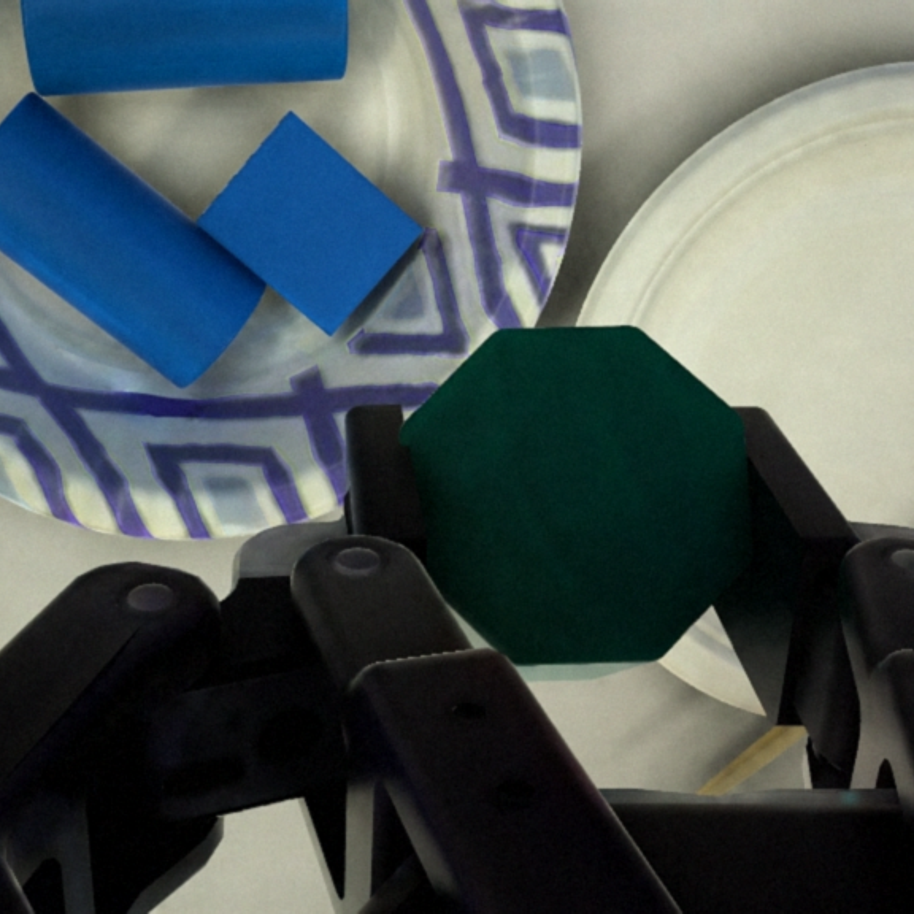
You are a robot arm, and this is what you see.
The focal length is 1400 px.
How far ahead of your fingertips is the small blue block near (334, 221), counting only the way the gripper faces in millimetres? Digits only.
118
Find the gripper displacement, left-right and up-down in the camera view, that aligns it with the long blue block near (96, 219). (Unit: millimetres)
left by 70 / up by 2
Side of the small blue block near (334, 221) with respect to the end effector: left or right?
left
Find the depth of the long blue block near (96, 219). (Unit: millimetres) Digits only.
268
